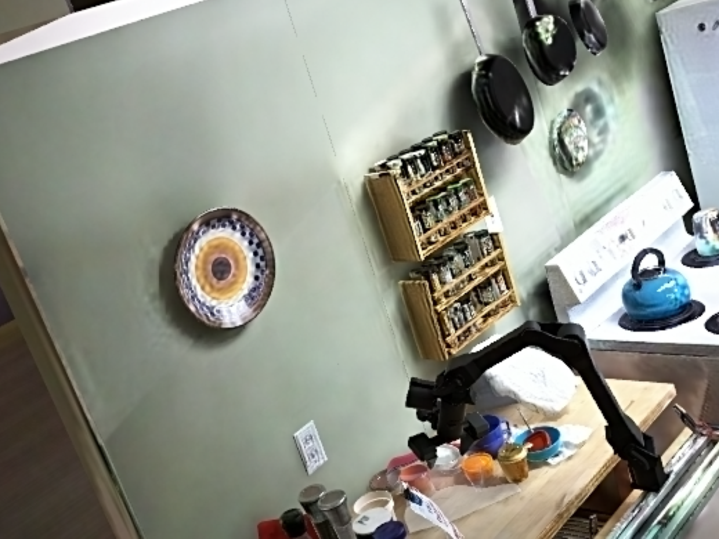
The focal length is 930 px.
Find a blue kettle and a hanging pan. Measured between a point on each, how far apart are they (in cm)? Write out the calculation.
Blue kettle: pixel (658, 304), depth ≈ 267.3 cm
Hanging pan: pixel (556, 65), depth ≈ 267.4 cm
Gap in the image plane ≈ 74.8 cm
Depth gap = 267.4 − 267.3 = 0.1 cm
Total distance = √(gap in the image plane² + depth gap²) = √(74.8² + 0.1²) = 74.8 cm
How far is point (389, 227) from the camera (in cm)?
239.4
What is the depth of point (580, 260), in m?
2.768
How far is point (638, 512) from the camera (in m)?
1.922
